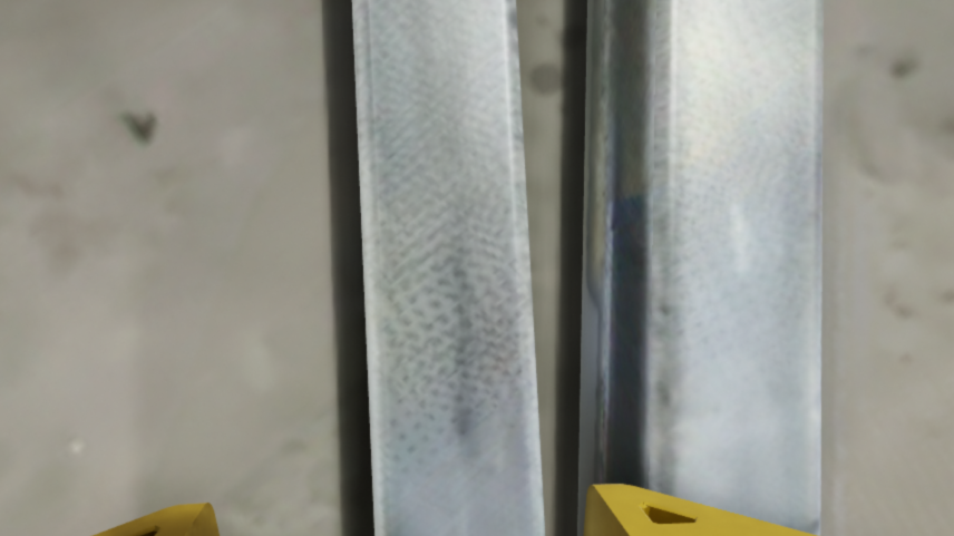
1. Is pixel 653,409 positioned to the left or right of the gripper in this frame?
Right.
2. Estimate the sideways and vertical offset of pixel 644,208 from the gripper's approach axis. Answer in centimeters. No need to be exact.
3 cm to the right, 4 cm up.
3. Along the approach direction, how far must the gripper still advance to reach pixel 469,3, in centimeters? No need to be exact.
4 cm.
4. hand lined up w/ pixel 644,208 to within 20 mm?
No.
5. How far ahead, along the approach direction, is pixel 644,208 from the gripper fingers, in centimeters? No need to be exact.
2 cm.
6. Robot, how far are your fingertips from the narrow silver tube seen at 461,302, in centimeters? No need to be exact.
3 cm.
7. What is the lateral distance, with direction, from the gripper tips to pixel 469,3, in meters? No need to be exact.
0.01 m to the right.
